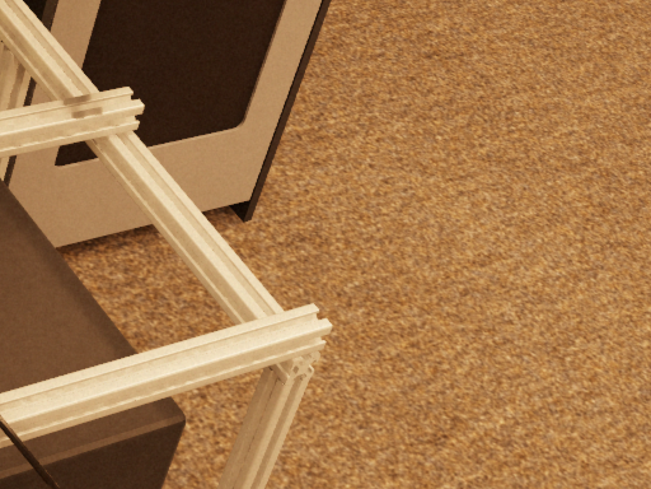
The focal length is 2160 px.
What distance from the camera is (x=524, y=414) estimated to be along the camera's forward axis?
2.01 metres

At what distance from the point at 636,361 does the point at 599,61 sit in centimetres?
51.1

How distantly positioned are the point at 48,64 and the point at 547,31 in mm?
1266

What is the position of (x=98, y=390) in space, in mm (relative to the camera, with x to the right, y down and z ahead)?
(-116, 75, 1111)

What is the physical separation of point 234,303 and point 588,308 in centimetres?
96.1

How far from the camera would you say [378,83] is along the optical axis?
2340 mm

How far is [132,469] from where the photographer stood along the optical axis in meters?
1.24

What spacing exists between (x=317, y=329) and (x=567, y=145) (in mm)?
1203

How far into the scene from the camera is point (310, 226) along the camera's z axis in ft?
6.96

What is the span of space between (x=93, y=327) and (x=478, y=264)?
92.9 centimetres

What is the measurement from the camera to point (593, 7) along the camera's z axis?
259.7 centimetres

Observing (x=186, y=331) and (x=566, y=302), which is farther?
(x=566, y=302)

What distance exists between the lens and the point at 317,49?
2355mm

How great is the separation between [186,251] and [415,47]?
1182mm

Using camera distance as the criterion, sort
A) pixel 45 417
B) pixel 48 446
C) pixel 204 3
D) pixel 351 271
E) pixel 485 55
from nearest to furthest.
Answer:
pixel 45 417 → pixel 48 446 → pixel 204 3 → pixel 351 271 → pixel 485 55

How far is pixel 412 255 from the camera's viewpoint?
2.13 m

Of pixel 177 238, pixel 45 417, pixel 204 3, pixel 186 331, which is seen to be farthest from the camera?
pixel 186 331

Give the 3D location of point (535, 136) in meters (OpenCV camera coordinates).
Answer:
(0.229, -0.117, 2.354)

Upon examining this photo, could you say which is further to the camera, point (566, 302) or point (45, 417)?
point (566, 302)

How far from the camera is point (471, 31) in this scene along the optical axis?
2.48 meters

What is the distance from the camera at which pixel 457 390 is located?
2004mm

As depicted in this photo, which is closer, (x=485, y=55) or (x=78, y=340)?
(x=78, y=340)

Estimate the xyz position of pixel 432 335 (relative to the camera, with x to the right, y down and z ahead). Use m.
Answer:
(0.102, 0.086, 2.053)
